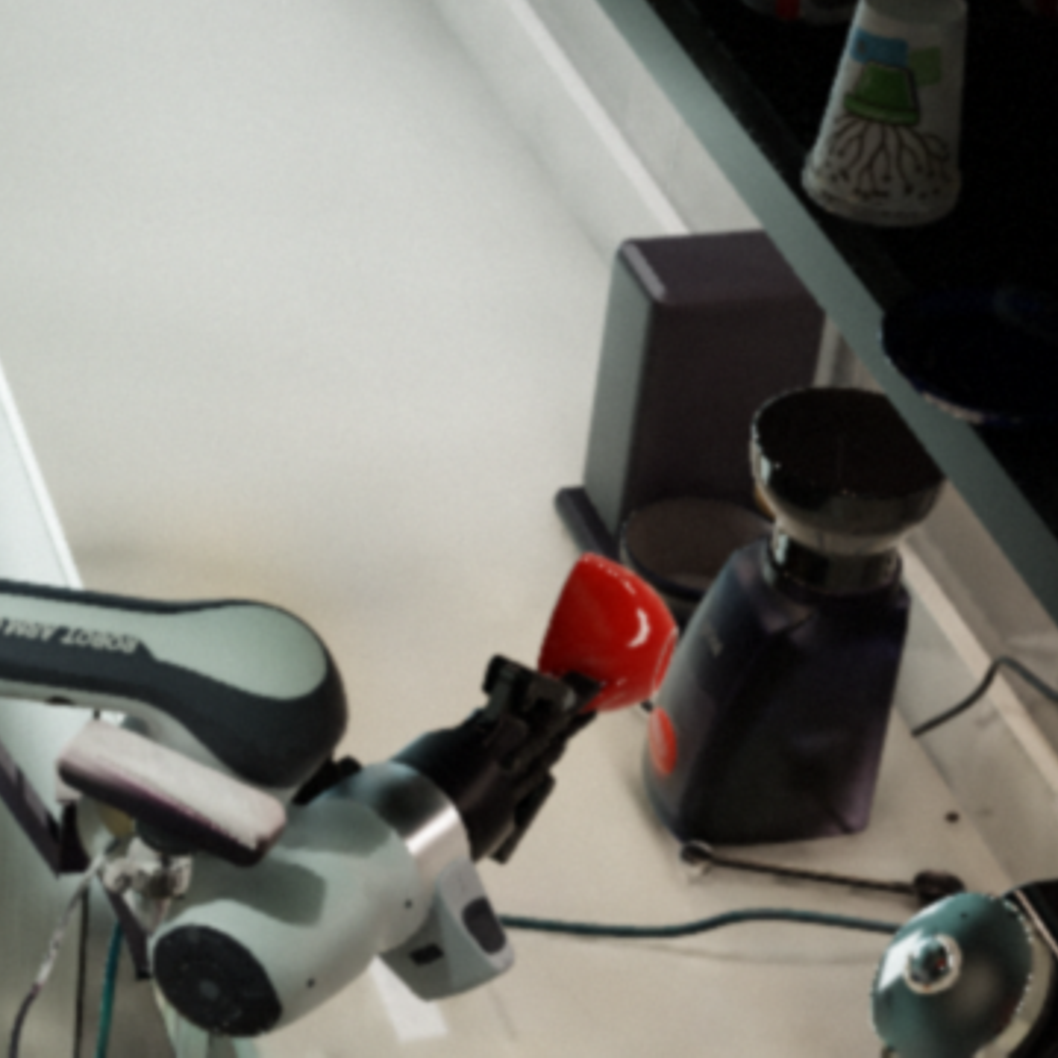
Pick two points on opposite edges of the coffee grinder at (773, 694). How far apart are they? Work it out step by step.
Physical span ≈ 14.1 cm
Edge pixels: (696, 680), (890, 716)
Span in pixels = √((890 − 696)² + (716 − 680)²) = 197 px
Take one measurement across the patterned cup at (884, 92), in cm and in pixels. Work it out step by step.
Physical span ≈ 7.0 cm
Edge pixels: (834, 91), (960, 96)
Span in pixels = √((960 − 834)² + (96 − 91)²) = 126 px
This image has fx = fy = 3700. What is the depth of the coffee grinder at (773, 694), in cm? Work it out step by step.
Depth = focal length × physical span ÷ span in pixels = 3700 × 14.1 ÷ 197 = 264.8 cm
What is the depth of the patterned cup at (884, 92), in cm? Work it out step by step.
Depth = focal length × physical span ÷ span in pixels = 3700 × 7.0 ÷ 126 = 205.6 cm
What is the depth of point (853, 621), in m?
2.588
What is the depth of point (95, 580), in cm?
289.5
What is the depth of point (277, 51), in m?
3.687
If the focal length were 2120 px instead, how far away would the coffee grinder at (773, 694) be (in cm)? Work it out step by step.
Depth = focal length × physical span ÷ span in pixels = 2120 × 14.1 ÷ 197 = 151.7 cm
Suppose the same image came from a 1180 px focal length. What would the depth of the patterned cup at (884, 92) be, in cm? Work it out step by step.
Depth = focal length × physical span ÷ span in pixels = 1180 × 7.0 ÷ 126 = 65.6 cm
